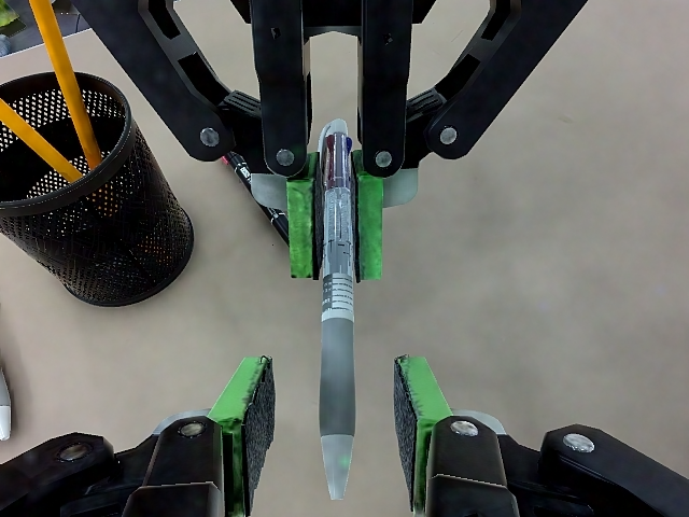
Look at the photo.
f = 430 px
- depth from camera for the yellow writing utensil at (68, 74)
- 20.2 cm
- the yellow pencil at (71, 173) further from lens than the pen at (334, 452)
- Yes
- Is the spot at (263, 200) more than 7 cm from where the picture was taken?
- Yes
- What is the distance between the camera and the spot at (186, 60)?
- 12.7 cm
- Distance of the spot at (159, 352) from the lens?
- 24.1 cm
